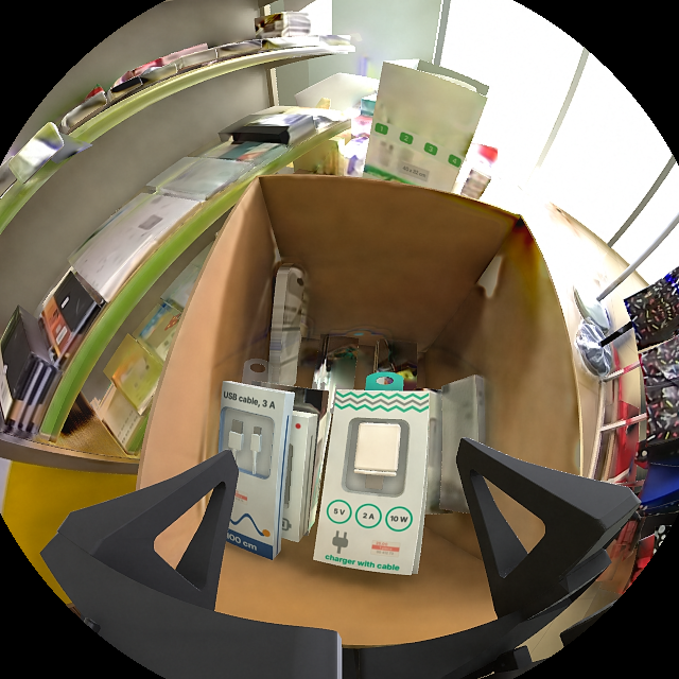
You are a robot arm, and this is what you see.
(1) Check whether the cable packaging at (251, 422) lies at a greater depth than the black orange rectangular block at (59, 319). Reply YES or NO.
Solution: NO
(2) How far does the yellow rectangular block at (142, 375) lie from the point of view of this shot, in cm?
Solution: 54.5cm
(3) depth of the point at (345, 592)
Answer in cm.
Solution: 15.3cm
(4) Tell me how far into the scene the point at (421, 247) sits, measured from the camera. Answer in cm.
Solution: 32.7cm
